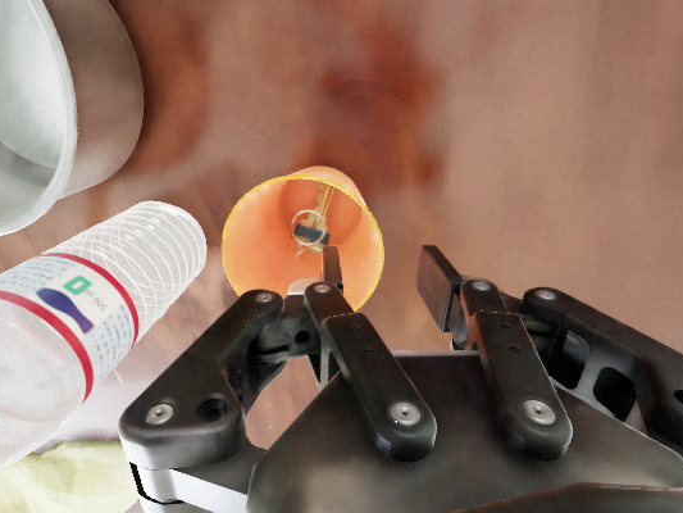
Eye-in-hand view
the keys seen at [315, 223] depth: 9 inches.
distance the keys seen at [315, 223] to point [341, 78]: 3 inches.
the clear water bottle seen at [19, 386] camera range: 5 inches.
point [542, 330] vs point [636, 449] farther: Point [542, 330].
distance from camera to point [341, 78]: 9 inches.
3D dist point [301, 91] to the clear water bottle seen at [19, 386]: 8 inches.
